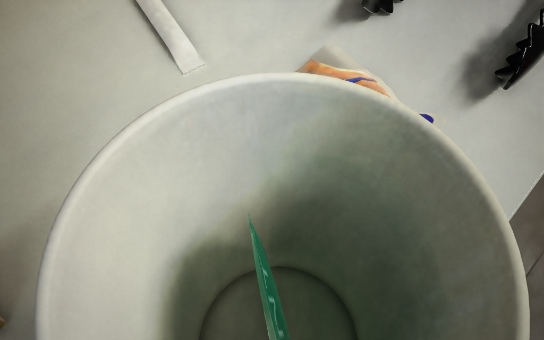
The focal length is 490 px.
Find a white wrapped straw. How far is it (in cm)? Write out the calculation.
Position in the image: (187, 61)
Edge pixels: (161, 38), (179, 26)
Size in pixels = sqrt((179 - 161)**2 + (38 - 26)**2) = 22 px
Physical size ~ 1.4 cm
Depth = focal length * physical size / size in pixels = 490 * 1.4 / 22 = 31.2 cm
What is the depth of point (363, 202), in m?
0.135
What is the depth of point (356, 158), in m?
0.122
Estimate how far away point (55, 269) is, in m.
0.089
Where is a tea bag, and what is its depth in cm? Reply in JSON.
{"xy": [280, 326], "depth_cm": 12.8}
